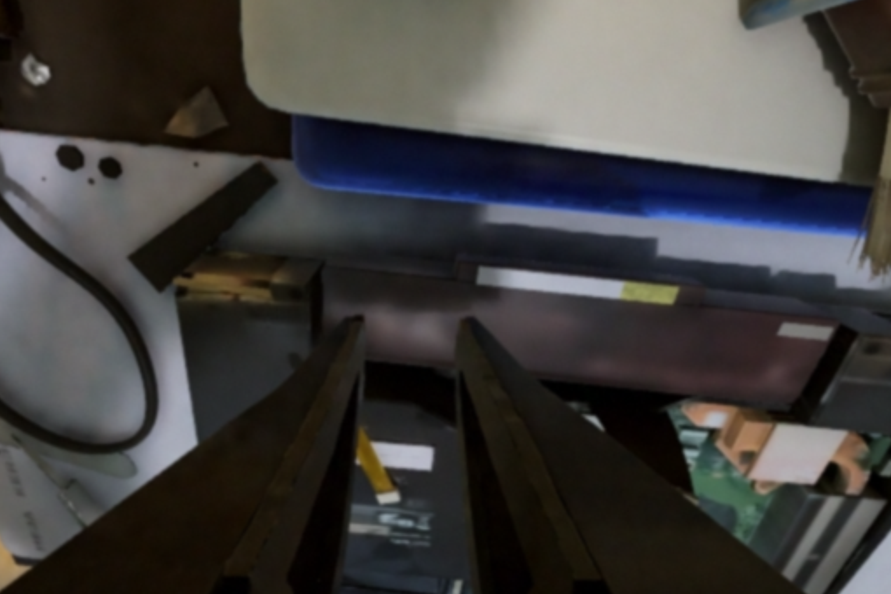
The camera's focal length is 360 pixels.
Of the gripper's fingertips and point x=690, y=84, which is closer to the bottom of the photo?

The gripper's fingertips

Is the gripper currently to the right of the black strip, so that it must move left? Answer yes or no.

Yes

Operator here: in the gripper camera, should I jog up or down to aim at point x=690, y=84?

Up

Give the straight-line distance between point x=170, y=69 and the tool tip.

14.6 cm

